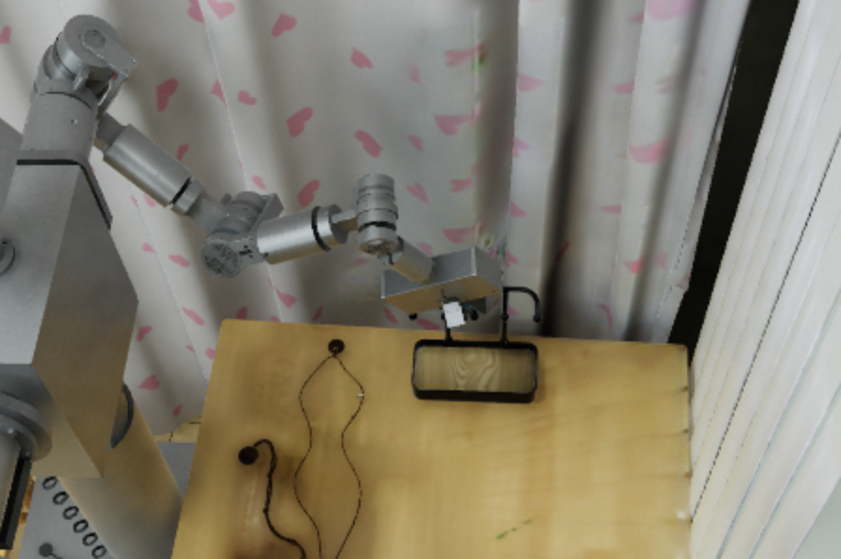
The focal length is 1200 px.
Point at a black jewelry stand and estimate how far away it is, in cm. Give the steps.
Pixel: (515, 368)
Opposite edges: (417, 341), (534, 346)
Apparent span = √((534 − 417)² + (346 − 341)²) = 117 px
True span ≈ 18.9 cm
Distance from the camera = focal length × true span / apparent span = 1200 × 18.9 / 117 = 193.8 cm
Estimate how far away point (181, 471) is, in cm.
234.6
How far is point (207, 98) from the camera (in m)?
1.91
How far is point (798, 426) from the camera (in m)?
1.13
